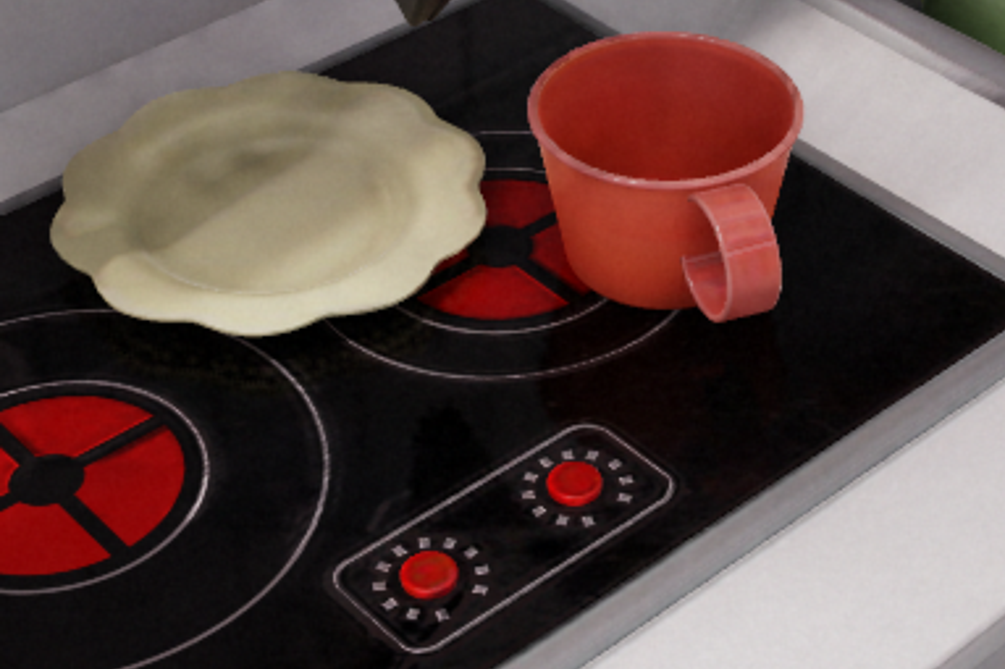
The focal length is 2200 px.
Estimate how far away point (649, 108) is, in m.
0.500
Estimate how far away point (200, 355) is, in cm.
46.4
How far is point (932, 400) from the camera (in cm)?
45.6
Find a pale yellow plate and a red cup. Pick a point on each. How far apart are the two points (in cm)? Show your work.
Pale yellow plate: pixel (339, 205), depth ≈ 50.3 cm
Red cup: pixel (701, 195), depth ≈ 44.7 cm
Offset across the image ≈ 8.2 cm
Depth offset = 50.3 − 44.7 = 5.6 cm
Total distance = √(offset across the image² + depth offset²) = √(8.2² + 5.6²) = 9.9 cm
